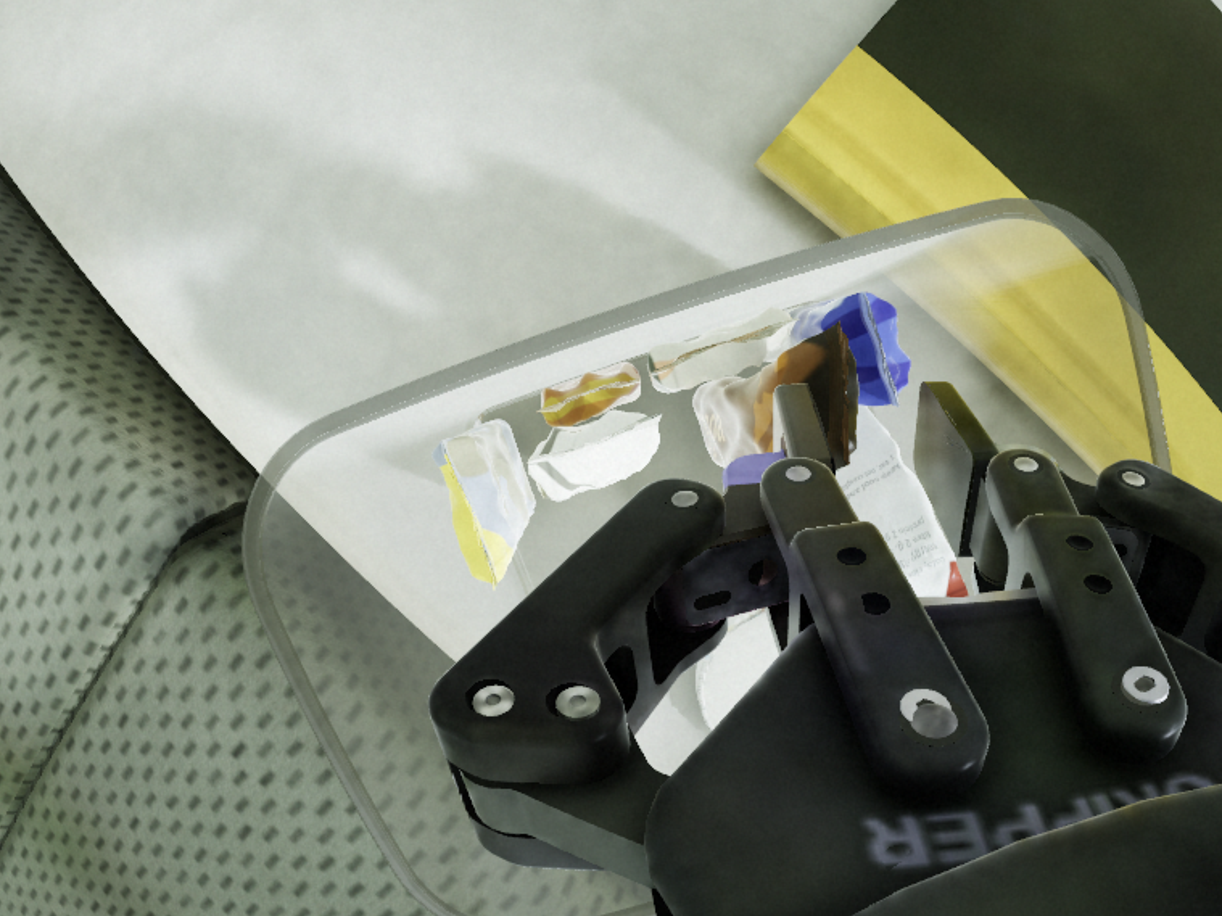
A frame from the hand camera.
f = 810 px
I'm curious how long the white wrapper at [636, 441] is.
It's about 3.1 centimetres long.
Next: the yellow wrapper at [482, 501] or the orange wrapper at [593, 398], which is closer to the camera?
the yellow wrapper
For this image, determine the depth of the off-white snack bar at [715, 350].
About 19.8 centimetres from the camera.
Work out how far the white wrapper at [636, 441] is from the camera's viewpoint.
It's 18.4 centimetres away.
